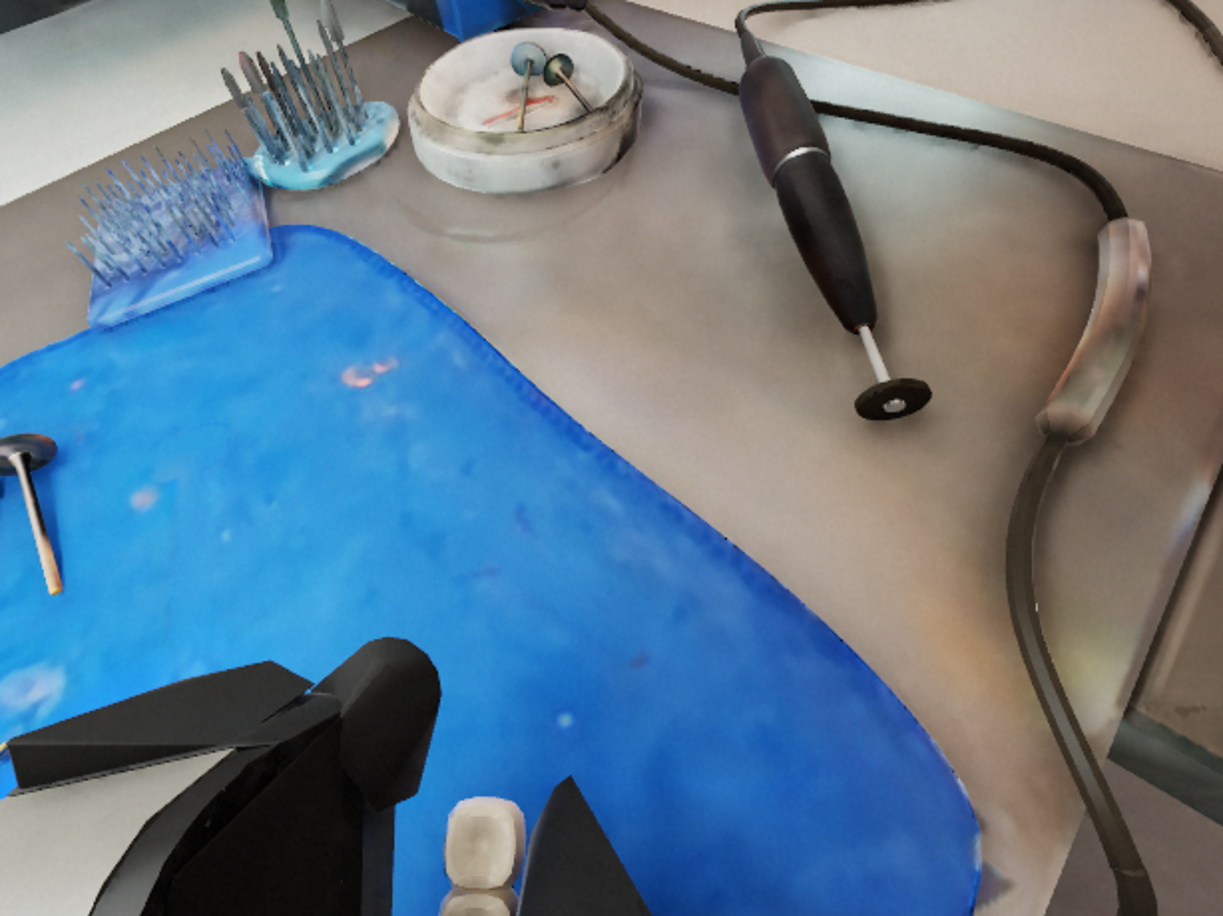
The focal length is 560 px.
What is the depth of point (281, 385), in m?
0.159
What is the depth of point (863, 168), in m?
0.199
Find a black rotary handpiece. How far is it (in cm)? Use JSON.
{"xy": [789, 166], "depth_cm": 17.7}
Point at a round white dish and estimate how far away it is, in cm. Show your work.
Position in the image: (445, 112)
Edges: (408, 111), (640, 111)
Span in the image = 640 − 408 = 232 px
Physical span ≈ 9.0 cm
Distance from the camera = focal length × physical span ÷ span in the image = 560 × 9.0 ÷ 232 = 21.7 cm
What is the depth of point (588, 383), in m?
0.155
